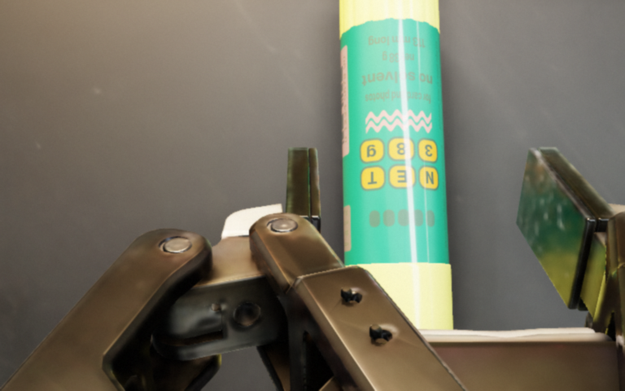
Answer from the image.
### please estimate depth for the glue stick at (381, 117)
187 millimeters

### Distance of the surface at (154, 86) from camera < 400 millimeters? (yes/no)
Yes

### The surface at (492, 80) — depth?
221 millimeters

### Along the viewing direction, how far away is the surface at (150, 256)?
112 millimeters

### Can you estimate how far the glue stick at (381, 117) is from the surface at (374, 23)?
28 millimeters

